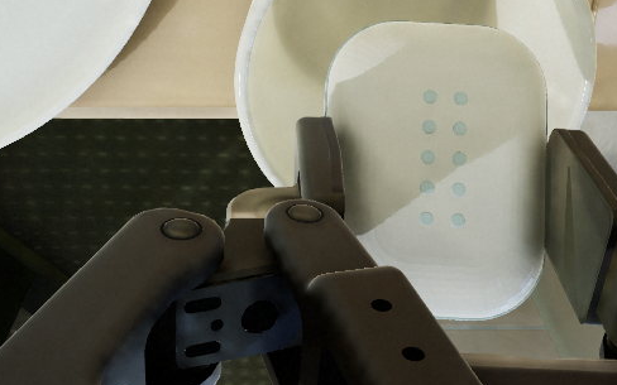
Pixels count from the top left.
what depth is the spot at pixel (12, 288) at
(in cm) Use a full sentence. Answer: The depth of the spot at pixel (12, 288) is 107.5 cm.
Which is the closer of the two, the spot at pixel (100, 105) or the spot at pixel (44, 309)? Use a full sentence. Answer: Looking at the spot at pixel (100, 105) and the spot at pixel (44, 309), the camera sits closer to the spot at pixel (44, 309).
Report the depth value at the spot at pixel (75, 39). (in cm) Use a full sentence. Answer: The range from the camera to the spot at pixel (75, 39) is 29.8 cm.
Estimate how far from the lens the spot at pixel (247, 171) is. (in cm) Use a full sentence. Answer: The z-distance from the camera to the spot at pixel (247, 171) is 115.0 cm.
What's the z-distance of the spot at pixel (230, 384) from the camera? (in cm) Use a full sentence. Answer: From the lens, the spot at pixel (230, 384) is about 132.9 cm away.
